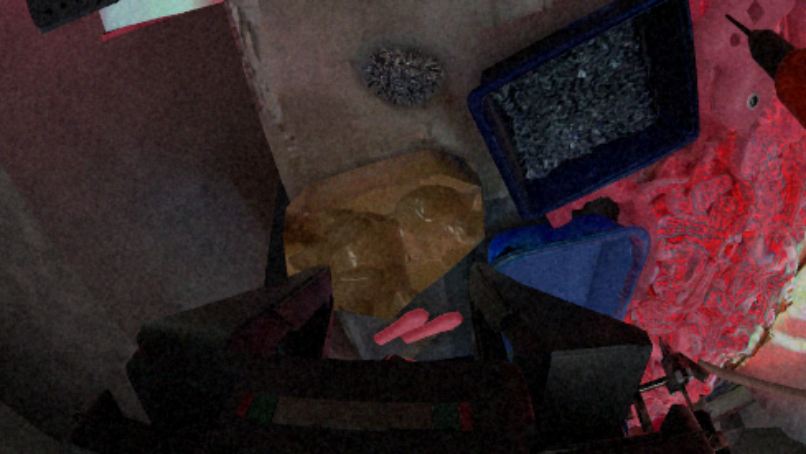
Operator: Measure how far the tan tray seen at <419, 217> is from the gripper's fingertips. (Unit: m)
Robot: 0.261 meters
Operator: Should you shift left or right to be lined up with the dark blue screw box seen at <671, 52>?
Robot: right
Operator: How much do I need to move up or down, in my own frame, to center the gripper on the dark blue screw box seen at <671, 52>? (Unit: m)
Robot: 0.077 meters up
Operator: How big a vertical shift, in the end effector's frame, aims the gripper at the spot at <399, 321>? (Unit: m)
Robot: 0.252 meters down
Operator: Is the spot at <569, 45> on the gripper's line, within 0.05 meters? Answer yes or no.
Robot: no
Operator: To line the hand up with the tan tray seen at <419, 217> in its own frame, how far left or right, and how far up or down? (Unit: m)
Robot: 0.004 meters right / 0.085 meters down
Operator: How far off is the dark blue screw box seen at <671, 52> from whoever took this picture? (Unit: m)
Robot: 0.314 meters
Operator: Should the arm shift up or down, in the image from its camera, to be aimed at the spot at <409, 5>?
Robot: up
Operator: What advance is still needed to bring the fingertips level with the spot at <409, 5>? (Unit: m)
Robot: 0.206 meters
